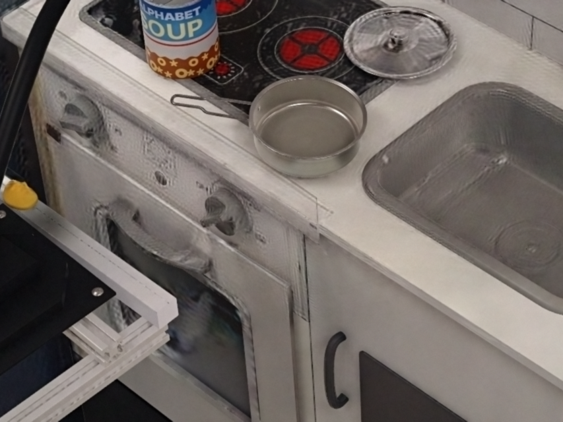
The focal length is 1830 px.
> What depth does the camera see the stove knob at (81, 120) at? Answer in feet.
~5.3 feet
> Estimate the camera's range to the silver pot lid at (431, 44). Answer in feet.
~5.2 feet
> What's the difference between how far point (156, 378) is and how far point (338, 64) is from the camera? Answer in feet.
~0.9 feet
> Which is further off, point (121, 216) or point (416, 277)?
point (121, 216)
